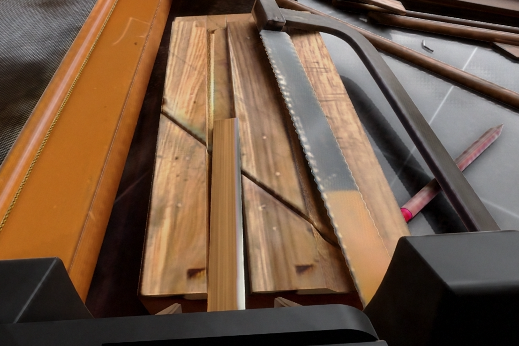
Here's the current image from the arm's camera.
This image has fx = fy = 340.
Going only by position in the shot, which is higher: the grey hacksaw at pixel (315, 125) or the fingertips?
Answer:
the grey hacksaw at pixel (315, 125)
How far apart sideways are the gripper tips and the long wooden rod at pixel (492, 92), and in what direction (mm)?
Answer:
right: 250mm
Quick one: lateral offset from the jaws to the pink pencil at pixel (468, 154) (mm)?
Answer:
right: 189mm
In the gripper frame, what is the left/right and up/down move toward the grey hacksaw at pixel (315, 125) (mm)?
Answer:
right: 66mm, up: 41mm
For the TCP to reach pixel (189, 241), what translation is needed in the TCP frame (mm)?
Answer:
left: 19mm, up: 2mm, forward: 42mm
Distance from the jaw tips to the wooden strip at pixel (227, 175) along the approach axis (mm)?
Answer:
~79mm
